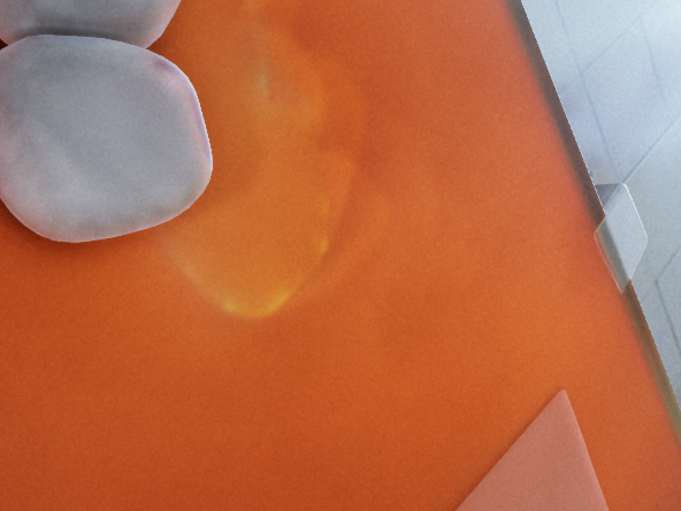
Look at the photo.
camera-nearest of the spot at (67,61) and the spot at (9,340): spot at (67,61)
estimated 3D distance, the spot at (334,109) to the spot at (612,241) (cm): 29
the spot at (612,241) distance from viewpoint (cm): 52
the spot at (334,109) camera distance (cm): 36
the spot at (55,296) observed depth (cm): 27
